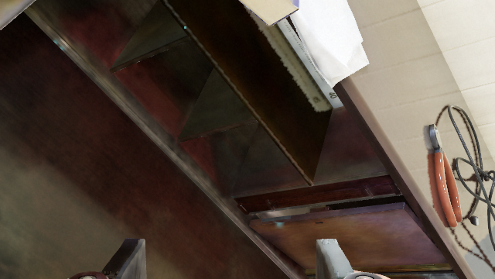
How far are you from point <1, 31>? Measure from the fingertips. Report lengths in cm.
Answer:
39.3 centimeters
How far are you from point <174, 268>? Measure from the fingertips. Report lengths in cm.
Answer:
42.0 centimeters
How far are you from point <32, 22>? Measure from the fingertips. Report lengths in cm.
Answer:
41.0 centimeters
